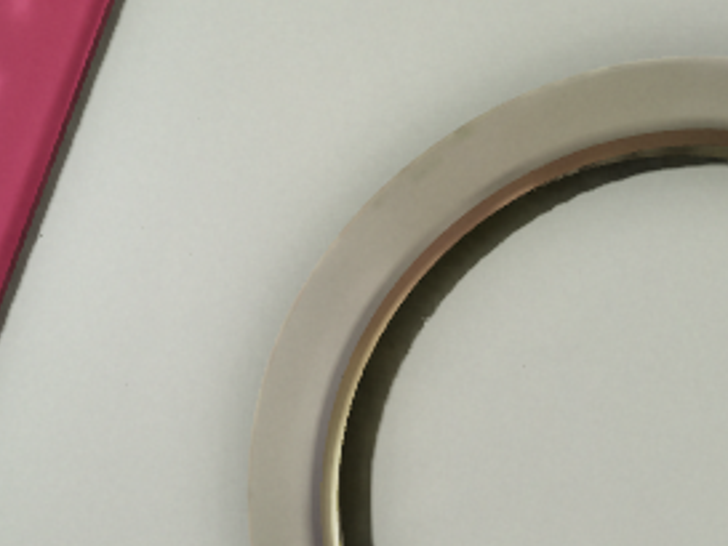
> The spot at pixel (486, 118) is how far from the spot at pixel (1, 97), in m? Return JSON.
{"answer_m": 0.057}
> The spot at pixel (52, 142) is how far from the spot at pixel (340, 331), in m? Return JSON.
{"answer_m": 0.041}
> The spot at pixel (324, 403) is how far from the spot at pixel (326, 395), in m? Return JSON.
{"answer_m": 0.001}
